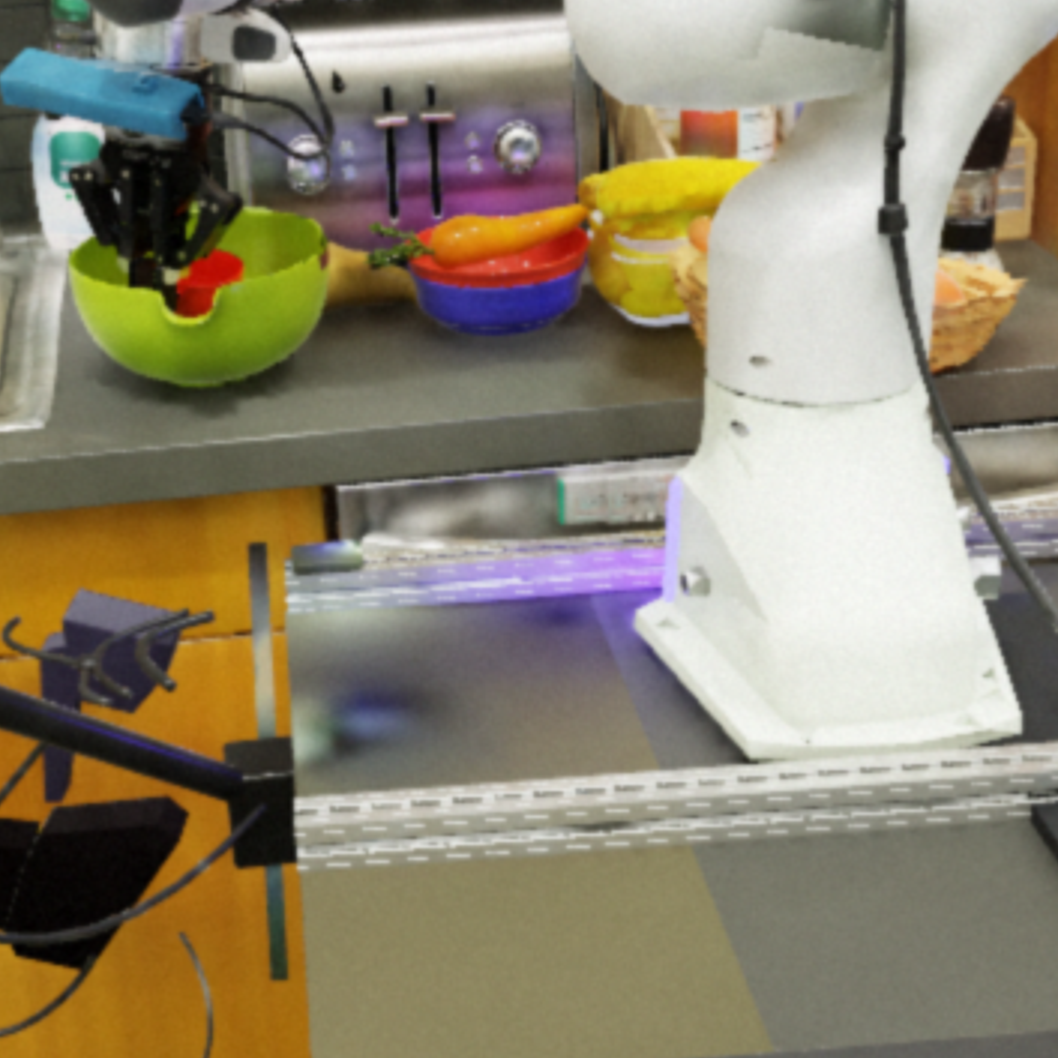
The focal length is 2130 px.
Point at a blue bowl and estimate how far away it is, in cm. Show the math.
Pixel: (445, 307)
Endpoints: (418, 302), (580, 291)
Size in the image = √((580 - 418)² + (302 - 291)²) = 162 px
True size ≈ 12.2 cm
Distance = focal length × true size / size in the image = 2130 × 12.2 / 162 = 160.4 cm
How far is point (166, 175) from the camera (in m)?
1.462
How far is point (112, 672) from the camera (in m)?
1.194
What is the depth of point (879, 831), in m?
0.960
